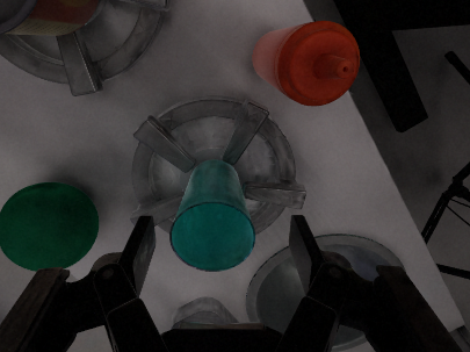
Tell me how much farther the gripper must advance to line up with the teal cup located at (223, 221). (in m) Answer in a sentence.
The axial distance from the jaws to the teal cup located at (223, 221) is 0.026 m.
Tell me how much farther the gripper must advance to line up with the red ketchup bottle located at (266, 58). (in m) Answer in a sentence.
The axial distance from the jaws to the red ketchup bottle located at (266, 58) is 0.007 m.
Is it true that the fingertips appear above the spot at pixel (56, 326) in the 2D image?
Yes.
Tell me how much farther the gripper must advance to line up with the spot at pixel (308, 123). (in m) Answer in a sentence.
The axial distance from the jaws to the spot at pixel (308, 123) is 0.067 m.
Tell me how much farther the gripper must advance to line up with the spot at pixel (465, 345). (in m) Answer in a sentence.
The axial distance from the jaws to the spot at pixel (465, 345) is 0.052 m.
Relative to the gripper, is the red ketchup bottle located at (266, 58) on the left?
No
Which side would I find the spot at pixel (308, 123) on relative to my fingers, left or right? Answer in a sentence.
Relative to the gripper, the spot at pixel (308, 123) is on the right.
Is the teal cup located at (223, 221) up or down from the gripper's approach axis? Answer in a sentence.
To aim directly at the teal cup located at (223, 221), the end effector must shift, in its own frame, down.
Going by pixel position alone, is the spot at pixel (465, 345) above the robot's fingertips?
No.
